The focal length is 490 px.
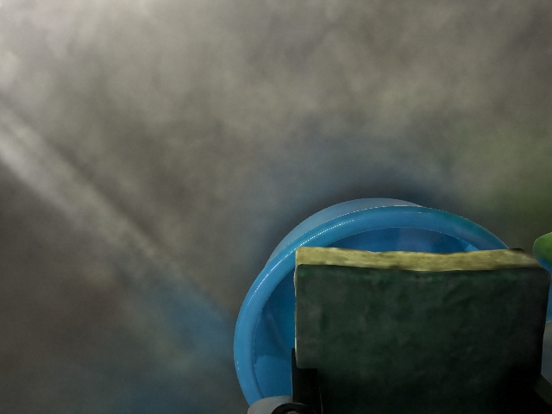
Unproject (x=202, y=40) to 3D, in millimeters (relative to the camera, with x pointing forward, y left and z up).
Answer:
(184, 27, 62)

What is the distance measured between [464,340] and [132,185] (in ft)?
0.464

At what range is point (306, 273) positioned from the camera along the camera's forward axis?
13.4cm

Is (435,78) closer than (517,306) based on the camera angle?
No

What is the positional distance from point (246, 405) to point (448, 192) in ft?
0.440

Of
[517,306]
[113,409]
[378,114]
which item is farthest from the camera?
[378,114]

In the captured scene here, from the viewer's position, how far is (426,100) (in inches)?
7.72

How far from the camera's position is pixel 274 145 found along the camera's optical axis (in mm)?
201

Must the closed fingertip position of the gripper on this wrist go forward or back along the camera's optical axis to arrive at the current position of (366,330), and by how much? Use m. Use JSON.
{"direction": "back", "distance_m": 0.025}

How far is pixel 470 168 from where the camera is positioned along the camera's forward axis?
209 millimetres

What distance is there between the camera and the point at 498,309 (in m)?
0.135

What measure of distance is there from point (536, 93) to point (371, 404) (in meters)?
0.138

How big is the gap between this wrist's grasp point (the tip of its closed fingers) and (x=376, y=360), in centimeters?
2.7

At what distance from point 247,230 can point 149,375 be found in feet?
0.233

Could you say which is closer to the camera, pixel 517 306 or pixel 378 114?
pixel 517 306

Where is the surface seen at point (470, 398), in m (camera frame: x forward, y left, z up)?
(0.146, -0.057, -0.056)

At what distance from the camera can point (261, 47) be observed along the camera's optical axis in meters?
0.186

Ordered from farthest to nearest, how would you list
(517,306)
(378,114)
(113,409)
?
1. (378,114)
2. (113,409)
3. (517,306)

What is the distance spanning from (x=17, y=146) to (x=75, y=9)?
0.059 meters

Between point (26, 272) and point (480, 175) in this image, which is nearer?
point (26, 272)

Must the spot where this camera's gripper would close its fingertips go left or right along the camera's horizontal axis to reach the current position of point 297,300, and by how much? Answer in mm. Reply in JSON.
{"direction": "left", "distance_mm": 35}

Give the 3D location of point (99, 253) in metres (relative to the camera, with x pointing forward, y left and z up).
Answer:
(0.209, 0.074, -0.019)

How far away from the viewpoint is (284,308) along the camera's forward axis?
9.10 inches

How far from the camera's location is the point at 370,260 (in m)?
0.141

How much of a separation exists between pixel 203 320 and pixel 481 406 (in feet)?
0.418

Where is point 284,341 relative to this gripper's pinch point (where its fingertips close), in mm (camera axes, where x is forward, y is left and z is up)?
(73, 37, -11)

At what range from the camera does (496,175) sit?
0.210m
